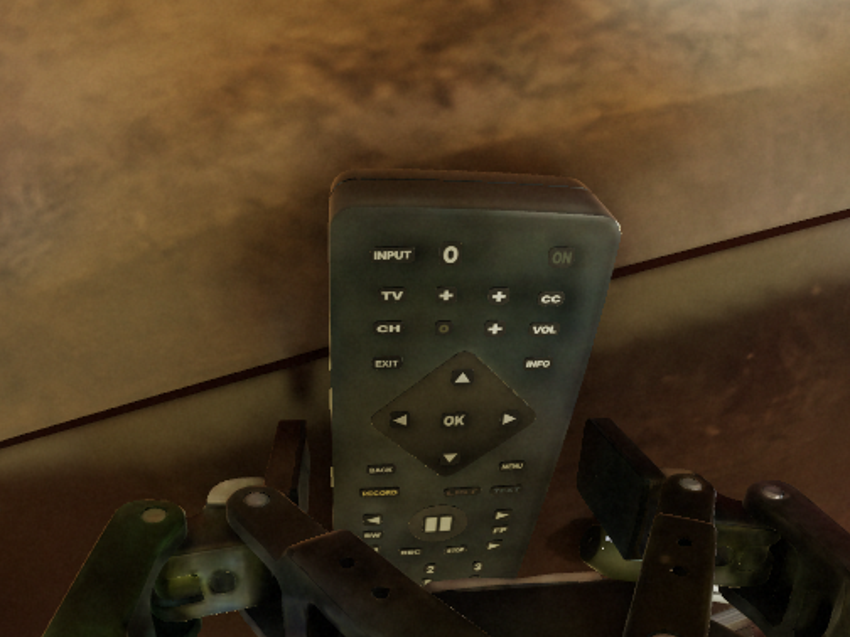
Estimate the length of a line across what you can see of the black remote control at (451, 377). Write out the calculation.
Actual span ≈ 5.4 cm
Edges: (330, 377), (583, 377)
Span in pixels = 583 - 330 = 253 px
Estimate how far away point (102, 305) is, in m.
0.15
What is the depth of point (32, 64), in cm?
11.8
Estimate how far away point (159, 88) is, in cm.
12.3
